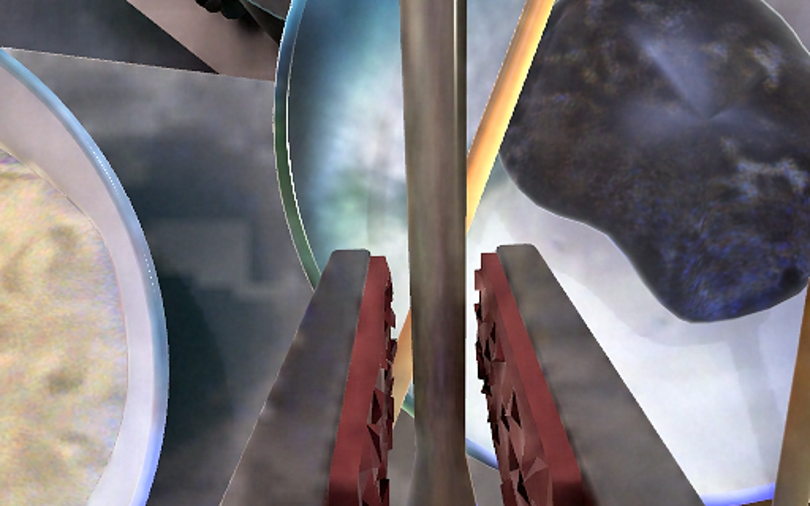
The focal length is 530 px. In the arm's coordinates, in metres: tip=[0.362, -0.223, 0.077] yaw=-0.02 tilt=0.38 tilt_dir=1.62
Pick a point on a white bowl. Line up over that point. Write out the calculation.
White bowl: pixel (57, 138)
Spot straight below the gripper: (434, 275)
Offset right in the image ≈ -0.121 m
Offset up in the image ≈ 0.047 m
Image right, in the arm's axes = (cos(yaw), sin(yaw)) = (cos(-0.02), sin(-0.02)) = (1.000, -0.020)
Image up, in the arm's axes = (-sin(yaw), cos(yaw)) = (0.020, 1.000)
Move = offset right × image right + offset up × image up = -0.121 × (1.000, -0.020) + 0.047 × (0.020, 1.000) = (-0.120, 0.049) m
New position = tip + move = (0.362, -0.223) + (-0.120, 0.049) = (0.242, -0.174) m
Length of the move = √((-0.120)² + 0.049²) = 0.130 m
Lined up already (within 0.02 m)? 0.130 ≥ 0.02, so no
